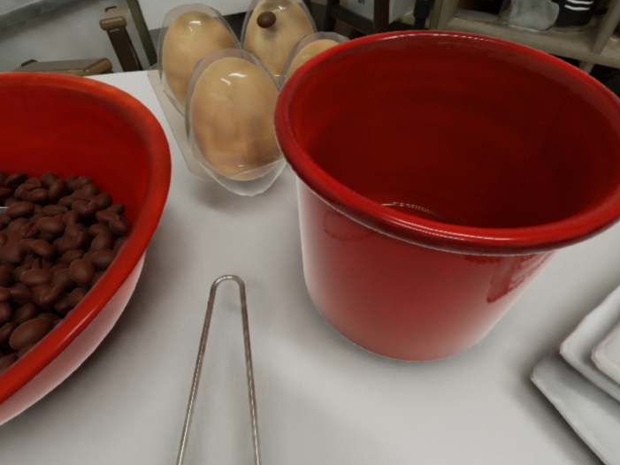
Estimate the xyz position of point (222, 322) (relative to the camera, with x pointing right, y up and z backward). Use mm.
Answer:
(-34, -35, -146)

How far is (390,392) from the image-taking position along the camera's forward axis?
128 millimetres

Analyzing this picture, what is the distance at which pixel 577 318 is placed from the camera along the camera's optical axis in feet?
0.472

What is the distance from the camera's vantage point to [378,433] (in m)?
0.121

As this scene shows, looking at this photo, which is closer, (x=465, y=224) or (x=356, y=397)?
(x=356, y=397)

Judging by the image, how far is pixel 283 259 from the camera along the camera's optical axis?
164 millimetres

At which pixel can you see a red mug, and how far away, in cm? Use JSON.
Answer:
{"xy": [389, 238], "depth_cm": 8.3}

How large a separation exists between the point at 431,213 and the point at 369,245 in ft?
0.321

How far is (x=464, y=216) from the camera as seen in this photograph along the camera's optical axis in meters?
0.166

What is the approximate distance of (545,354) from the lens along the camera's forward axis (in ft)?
0.444

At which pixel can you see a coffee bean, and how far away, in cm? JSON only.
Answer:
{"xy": [40, 328], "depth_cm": 11.6}

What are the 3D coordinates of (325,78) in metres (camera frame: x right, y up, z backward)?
(0.005, 0.049, -0.117)

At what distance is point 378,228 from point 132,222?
0.395ft

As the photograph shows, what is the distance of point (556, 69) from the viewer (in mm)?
109

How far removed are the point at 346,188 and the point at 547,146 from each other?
81 mm

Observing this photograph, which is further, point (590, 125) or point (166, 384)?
point (166, 384)

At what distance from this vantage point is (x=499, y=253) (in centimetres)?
7.0

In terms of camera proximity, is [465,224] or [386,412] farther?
[465,224]

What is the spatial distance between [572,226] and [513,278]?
0.073 feet
